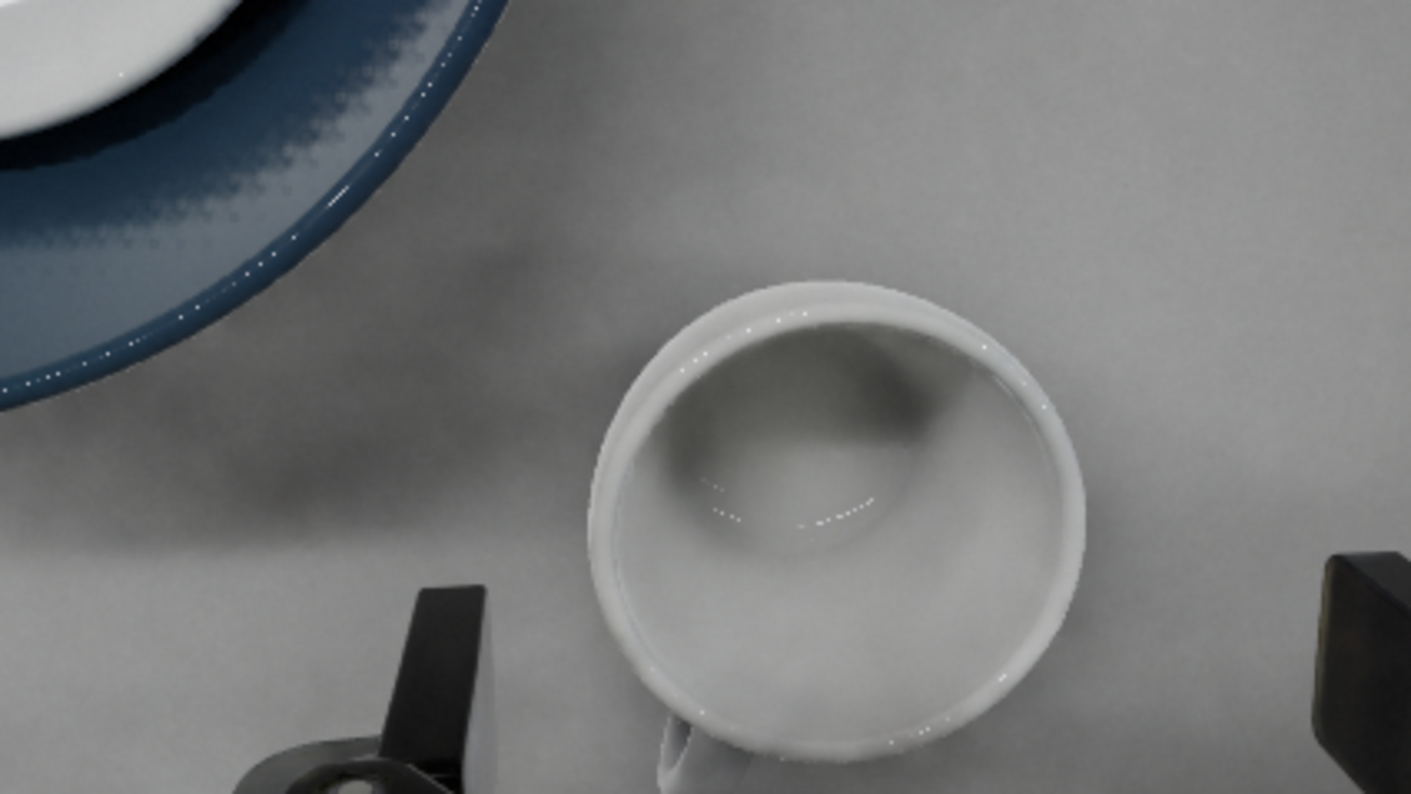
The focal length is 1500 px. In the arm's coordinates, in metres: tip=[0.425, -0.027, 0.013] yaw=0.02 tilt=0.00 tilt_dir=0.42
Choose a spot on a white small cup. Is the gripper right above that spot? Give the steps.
White small cup: pixel (808, 503)
Spot straight below the gripper: (797, 424)
Error right in the image ≈ 0.002 m
Error up in the image ≈ -0.013 m
Image right, in the arm's axes = (cos(yaw), sin(yaw)) = (cos(0.02), sin(0.02)) = (1.000, 0.020)
Image up, in the arm's axes = (-sin(yaw), cos(yaw)) = (-0.020, 1.000)
Move = error right × image right + error up × image up = 0.002 × (1.000, 0.020) + (-0.013) × (-0.020, 1.000) = (0.002, -0.013) m
New position = tip + move = (0.425, -0.027) + (0.002, -0.013) = (0.427, -0.040) m
Length of the move = √(0.002² + (-0.013)²) = 0.013 m
Lined up (within 0.02 m)? 0.013 < 0.02, so yes
